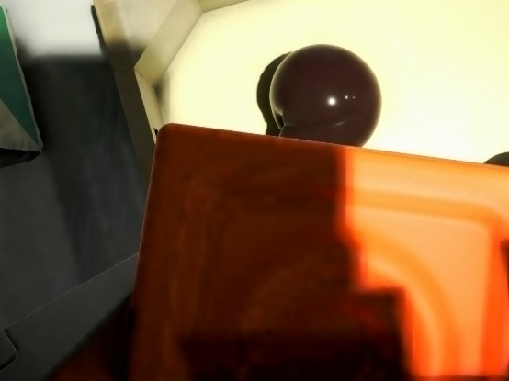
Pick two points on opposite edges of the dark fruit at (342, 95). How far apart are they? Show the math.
Physical size ≈ 4.8 cm
Edges: (271, 86), (382, 100)
Apparent size = √((382 − 271)² + (100 − 86)²) = 112 px
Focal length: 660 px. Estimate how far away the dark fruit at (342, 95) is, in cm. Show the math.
Depth = focal length × physical size ÷ apparent size = 660 × 4.8 ÷ 112 = 28.3 cm
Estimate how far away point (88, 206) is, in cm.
31.9
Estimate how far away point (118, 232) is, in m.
0.32
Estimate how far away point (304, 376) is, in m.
0.08
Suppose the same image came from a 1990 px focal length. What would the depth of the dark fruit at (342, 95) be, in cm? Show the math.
Depth = focal length × physical size ÷ apparent size = 1990 × 4.8 ÷ 112 = 85.3 cm
